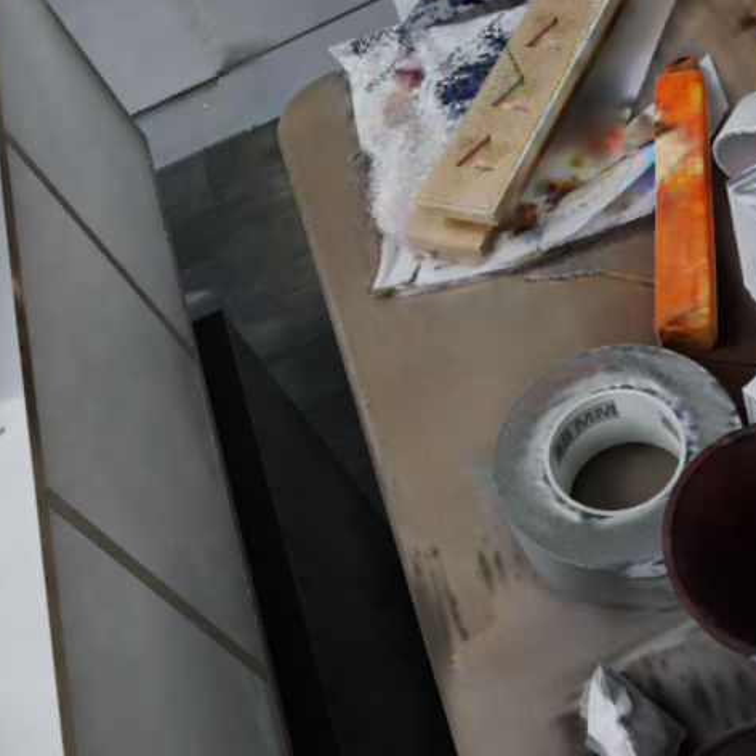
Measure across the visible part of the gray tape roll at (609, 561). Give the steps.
Physical size ≈ 12.1 cm
Edges: (562, 592), (649, 346)
Size in pixels = √((649 − 562)² + (592 − 346)²) = 261 px
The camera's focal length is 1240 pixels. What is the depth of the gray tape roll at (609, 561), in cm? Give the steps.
Distance from the camera = focal length × physical size / size in pixels = 1240 × 12.1 / 261 = 57.5 cm
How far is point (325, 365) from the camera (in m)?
1.697
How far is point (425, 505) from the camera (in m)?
0.633
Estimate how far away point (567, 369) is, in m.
0.594
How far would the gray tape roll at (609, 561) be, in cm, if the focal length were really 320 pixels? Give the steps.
Distance from the camera = focal length × physical size / size in pixels = 320 × 12.1 / 261 = 14.8 cm
